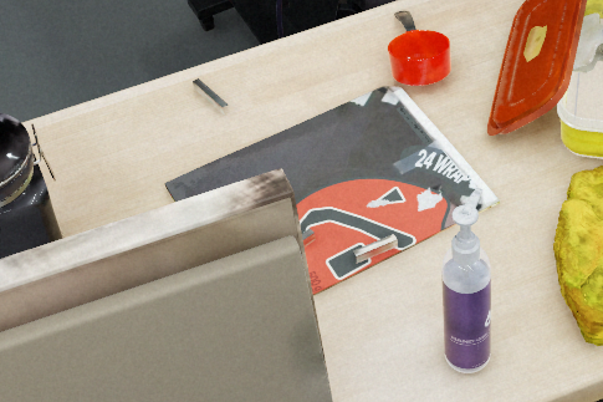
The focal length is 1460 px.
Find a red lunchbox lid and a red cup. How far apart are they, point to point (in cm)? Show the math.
Red lunchbox lid: at (529, 91), depth ~ 161.8 cm
Red cup: at (410, 51), depth ~ 174.4 cm
Offset in the image plane ~ 13.1 cm
Depth offset = 174.4 - 161.8 = 12.6 cm
Total distance = sqrt(offset in the image plane**2 + depth offset**2) = sqrt(13.1**2 + 12.6**2) = 18.2 cm
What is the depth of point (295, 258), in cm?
110.2
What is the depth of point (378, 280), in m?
1.509
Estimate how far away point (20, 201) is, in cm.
145.0
